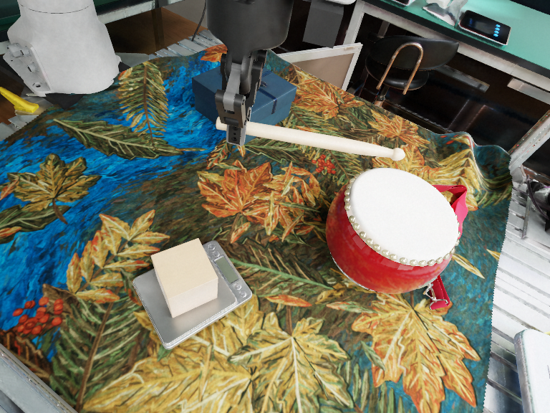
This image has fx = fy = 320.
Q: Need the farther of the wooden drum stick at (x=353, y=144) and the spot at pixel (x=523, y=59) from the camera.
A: The spot at pixel (x=523, y=59).
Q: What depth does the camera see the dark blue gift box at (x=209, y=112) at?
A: 0.65 m.
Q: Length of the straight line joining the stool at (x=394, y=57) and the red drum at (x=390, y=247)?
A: 1.14 m.
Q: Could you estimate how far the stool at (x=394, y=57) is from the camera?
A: 1.28 m.
